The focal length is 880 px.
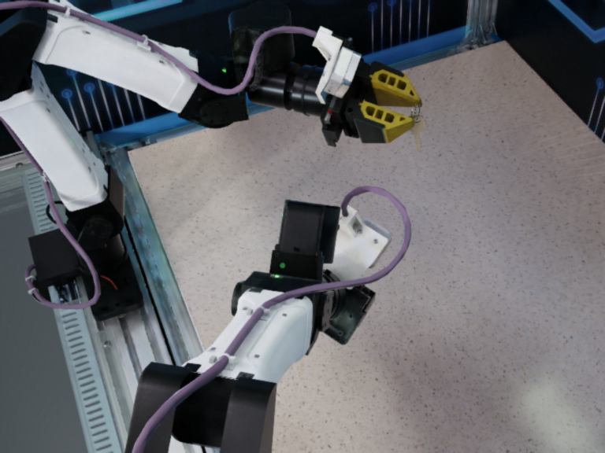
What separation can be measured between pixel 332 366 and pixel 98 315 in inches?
12.55

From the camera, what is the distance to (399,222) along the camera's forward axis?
4.234ft

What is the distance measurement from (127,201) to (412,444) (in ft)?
1.983

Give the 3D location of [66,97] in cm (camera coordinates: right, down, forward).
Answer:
(-37.8, -20.8, 140.7)

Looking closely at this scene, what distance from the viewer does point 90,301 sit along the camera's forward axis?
1.115 meters

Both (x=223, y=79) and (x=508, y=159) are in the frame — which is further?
(x=508, y=159)

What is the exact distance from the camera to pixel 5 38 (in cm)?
90.8

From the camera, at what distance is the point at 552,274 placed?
1.210 metres

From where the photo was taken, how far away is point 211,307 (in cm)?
120.4

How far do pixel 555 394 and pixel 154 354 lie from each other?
0.518 m

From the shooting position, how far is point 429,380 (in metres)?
1.106

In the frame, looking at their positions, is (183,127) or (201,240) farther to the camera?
(183,127)

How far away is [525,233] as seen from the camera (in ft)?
4.145

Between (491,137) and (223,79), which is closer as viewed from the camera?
(223,79)

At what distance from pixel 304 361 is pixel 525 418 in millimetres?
283

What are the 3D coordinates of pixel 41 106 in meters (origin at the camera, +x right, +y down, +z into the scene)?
(-0.298, -0.137, 1.002)

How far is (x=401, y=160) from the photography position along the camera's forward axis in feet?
4.529
